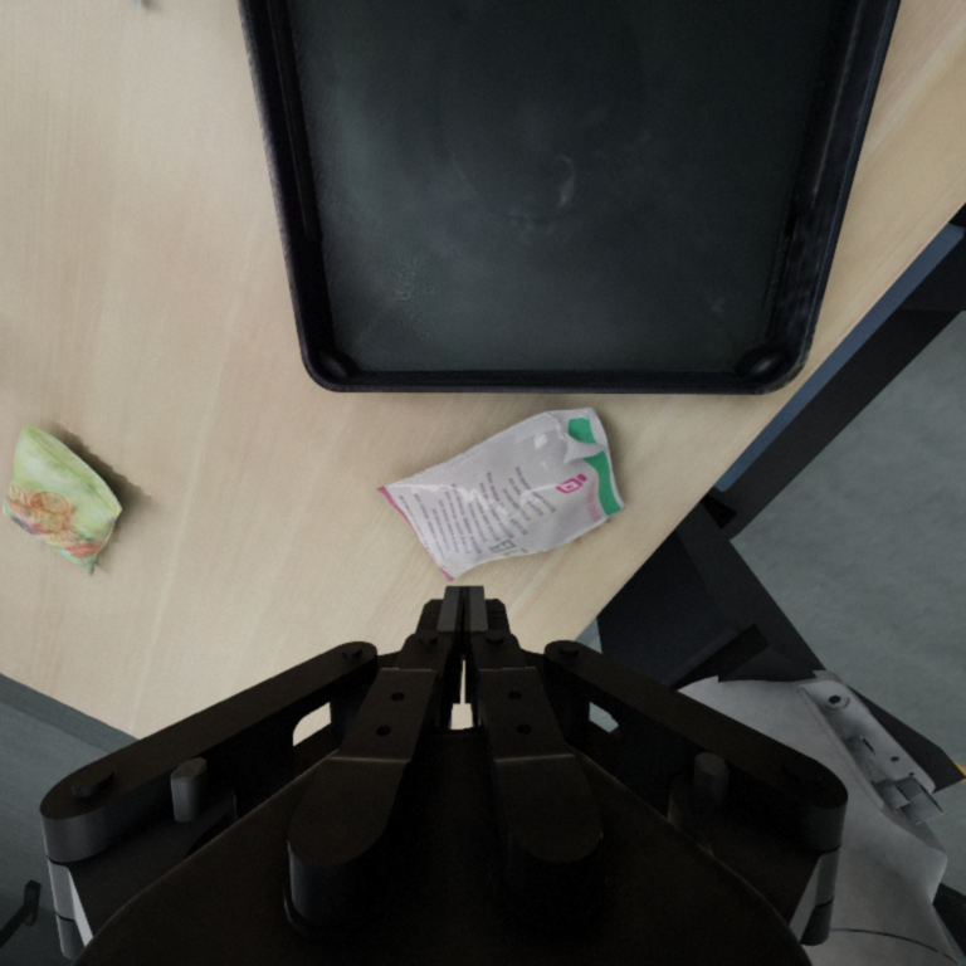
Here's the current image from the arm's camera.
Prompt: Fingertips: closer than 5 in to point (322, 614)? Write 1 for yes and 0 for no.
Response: 0

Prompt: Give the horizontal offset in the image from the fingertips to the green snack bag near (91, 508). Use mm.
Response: 312 mm to the left

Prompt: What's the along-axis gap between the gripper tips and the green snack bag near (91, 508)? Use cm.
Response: ~20.7 cm

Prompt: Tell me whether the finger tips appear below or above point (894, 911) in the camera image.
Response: above

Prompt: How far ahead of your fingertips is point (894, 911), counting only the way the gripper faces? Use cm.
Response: ~3.5 cm

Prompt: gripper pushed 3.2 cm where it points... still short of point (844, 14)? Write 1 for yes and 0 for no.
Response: 1

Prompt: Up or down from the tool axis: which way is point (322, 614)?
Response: down

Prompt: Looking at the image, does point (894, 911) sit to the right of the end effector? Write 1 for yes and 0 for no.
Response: 1

